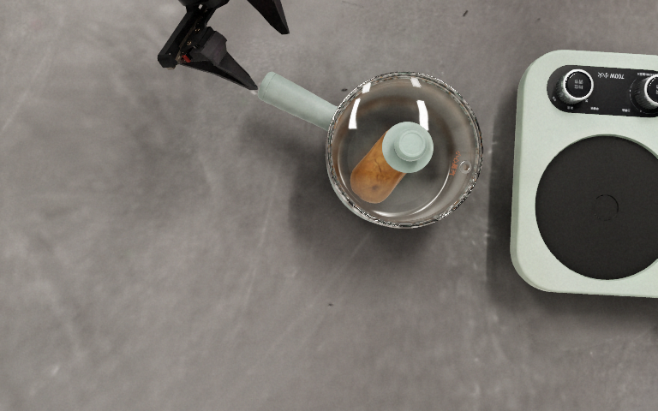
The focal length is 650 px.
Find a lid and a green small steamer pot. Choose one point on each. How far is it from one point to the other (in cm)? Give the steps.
Lid: at (417, 169), depth ≈ 62.7 cm
Green small steamer pot: at (285, 92), depth ≈ 66.4 cm
Difference across the image ≈ 15.3 cm
Depth difference = 66.4 - 62.7 = 3.7 cm
Total distance = sqrt(difference across the image^2 + depth difference^2) = sqrt(15.3^2 + 3.7^2) = 15.7 cm
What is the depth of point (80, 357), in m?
0.719
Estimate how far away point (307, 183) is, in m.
0.734
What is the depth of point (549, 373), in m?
0.734
